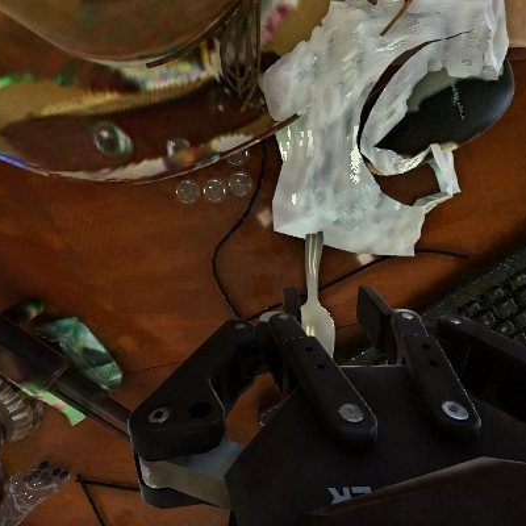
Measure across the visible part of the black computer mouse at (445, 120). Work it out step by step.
Actual size ≈ 4.8 cm
Opposite edges: (436, 71), (451, 151)
Size in pixels = √((451 - 436)² + (151 - 71)²) = 81 px
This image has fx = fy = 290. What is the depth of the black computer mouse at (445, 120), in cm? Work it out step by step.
Distance from the camera = focal length · actual size / size in pixels = 290 · 4.8 / 81 = 17.2 cm
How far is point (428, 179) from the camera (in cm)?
21.8
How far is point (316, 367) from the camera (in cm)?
8.4
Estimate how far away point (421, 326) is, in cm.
11.6
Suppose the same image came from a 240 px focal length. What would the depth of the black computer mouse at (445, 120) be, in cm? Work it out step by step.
Distance from the camera = focal length · actual size / size in pixels = 240 · 4.8 / 81 = 14.2 cm
